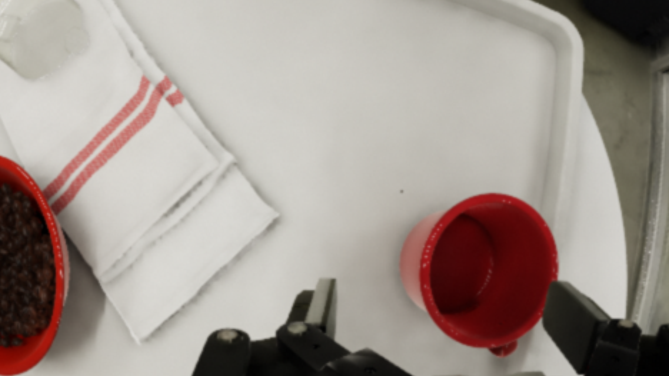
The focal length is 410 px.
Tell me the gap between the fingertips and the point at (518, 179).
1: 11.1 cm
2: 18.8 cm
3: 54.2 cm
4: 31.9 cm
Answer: 2
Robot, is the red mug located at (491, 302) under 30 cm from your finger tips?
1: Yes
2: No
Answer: 1
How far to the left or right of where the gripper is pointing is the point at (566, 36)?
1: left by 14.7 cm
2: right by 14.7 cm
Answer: 2
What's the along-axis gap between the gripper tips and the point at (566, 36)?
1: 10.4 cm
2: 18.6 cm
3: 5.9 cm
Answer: 2
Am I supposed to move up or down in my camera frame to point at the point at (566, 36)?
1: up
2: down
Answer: 1
